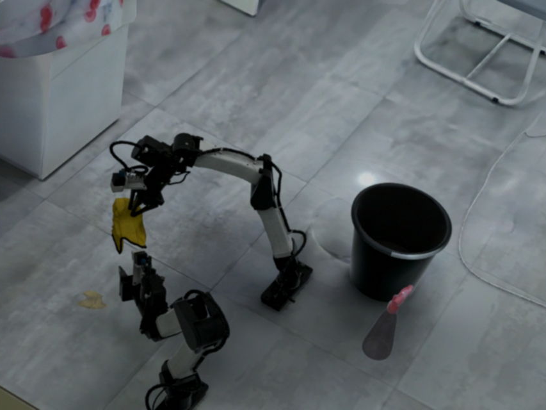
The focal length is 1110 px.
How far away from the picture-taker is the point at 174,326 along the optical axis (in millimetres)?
2700

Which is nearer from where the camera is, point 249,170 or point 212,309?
point 212,309

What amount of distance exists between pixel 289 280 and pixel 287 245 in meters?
0.137

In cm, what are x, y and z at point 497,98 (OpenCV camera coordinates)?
(84.4, -40.0, 415.4)

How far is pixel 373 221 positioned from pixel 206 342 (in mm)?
954

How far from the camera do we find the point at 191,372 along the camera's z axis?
2758 millimetres

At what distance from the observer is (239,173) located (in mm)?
2939

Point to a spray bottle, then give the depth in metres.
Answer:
(383, 337), 3.080 metres

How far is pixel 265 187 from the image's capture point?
294.1 centimetres

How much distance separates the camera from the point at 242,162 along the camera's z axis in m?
2.925

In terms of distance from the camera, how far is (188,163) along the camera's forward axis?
290.2 cm

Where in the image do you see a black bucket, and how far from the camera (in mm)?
(392, 236), 3404 mm

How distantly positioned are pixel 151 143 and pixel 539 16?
5.546ft

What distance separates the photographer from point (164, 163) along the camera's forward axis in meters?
2.922

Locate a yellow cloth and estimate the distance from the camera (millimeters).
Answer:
(121, 217), 3013 millimeters

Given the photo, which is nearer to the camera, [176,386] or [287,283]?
[176,386]

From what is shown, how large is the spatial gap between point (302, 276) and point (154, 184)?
59.1 centimetres

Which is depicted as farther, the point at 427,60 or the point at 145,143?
the point at 427,60

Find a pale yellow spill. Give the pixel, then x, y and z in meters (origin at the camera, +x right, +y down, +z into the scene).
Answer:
(92, 300), at (-0.508, 0.268, 3.117)

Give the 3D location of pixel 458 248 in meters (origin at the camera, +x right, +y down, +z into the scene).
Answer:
(0.592, 0.138, 3.525)

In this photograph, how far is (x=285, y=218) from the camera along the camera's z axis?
10.092ft
